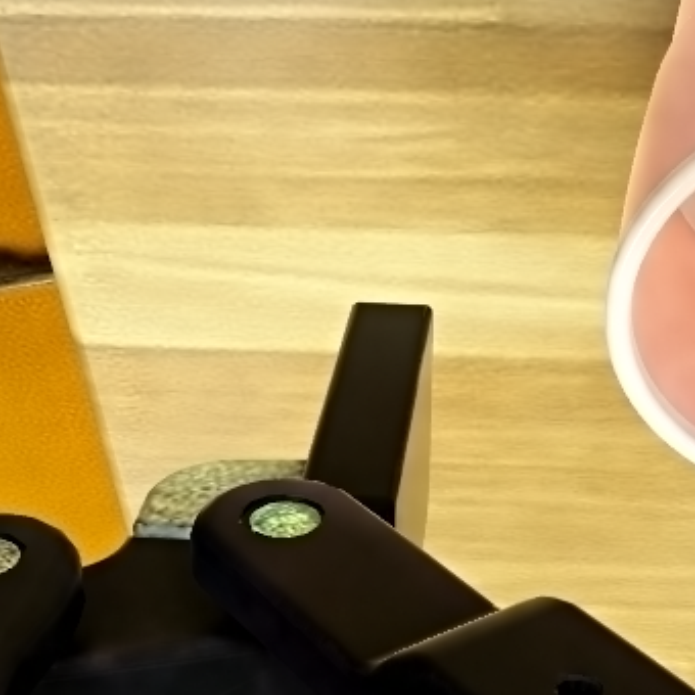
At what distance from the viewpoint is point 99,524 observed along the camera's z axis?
1.487 metres

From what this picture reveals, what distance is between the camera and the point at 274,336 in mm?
300

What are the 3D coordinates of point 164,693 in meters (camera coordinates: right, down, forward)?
(-0.012, 0.023, 0.114)

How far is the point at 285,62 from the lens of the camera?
26.1 centimetres

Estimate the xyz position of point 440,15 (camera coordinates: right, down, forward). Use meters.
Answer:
(0.013, -0.047, 0.252)

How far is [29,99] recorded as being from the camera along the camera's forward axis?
27.3cm

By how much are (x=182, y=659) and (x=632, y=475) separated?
0.684 ft

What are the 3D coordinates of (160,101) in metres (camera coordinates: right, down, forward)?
(-0.028, -0.037, 0.270)

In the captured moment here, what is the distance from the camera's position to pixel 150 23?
260mm

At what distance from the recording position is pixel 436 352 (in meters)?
0.298

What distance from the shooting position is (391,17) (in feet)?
0.831

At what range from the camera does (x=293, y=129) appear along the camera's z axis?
27.0 centimetres

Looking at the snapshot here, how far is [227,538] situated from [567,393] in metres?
0.195

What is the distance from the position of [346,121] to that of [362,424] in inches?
5.46

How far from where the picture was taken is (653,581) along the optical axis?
0.332m
